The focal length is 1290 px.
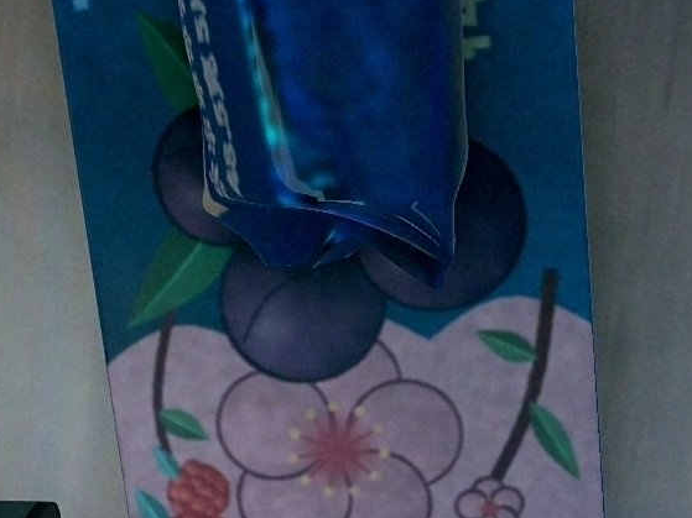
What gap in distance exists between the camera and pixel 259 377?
242 mm

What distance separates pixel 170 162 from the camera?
0.234 m

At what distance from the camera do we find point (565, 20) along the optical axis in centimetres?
22.7

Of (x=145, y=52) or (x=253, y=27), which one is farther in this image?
(x=145, y=52)

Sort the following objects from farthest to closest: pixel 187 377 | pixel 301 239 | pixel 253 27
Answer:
pixel 187 377
pixel 301 239
pixel 253 27

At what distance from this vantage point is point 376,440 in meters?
0.244

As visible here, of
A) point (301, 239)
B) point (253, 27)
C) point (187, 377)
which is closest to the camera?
point (253, 27)

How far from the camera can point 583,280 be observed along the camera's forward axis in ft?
0.776

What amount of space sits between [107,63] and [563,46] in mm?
81

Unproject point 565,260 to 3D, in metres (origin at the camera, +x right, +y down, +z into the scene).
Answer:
(0.040, 0.000, 0.236)

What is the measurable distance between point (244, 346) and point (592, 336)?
6.5cm

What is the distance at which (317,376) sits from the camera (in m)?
0.242

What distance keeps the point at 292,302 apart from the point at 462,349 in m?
0.033

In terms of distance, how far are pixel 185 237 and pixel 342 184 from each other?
5.5 cm

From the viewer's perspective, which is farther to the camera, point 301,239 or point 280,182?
point 301,239

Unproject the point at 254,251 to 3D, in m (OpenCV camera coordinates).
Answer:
(-0.017, -0.001, 0.237)

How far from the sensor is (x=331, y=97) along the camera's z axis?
18.8cm

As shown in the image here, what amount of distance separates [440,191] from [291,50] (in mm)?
31

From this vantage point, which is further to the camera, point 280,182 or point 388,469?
point 388,469

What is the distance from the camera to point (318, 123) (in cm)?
18.9

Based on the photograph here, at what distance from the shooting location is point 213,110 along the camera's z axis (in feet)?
0.652

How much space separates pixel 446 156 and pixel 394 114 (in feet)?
0.040

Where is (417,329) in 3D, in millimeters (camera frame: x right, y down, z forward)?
(13, 13, 239)
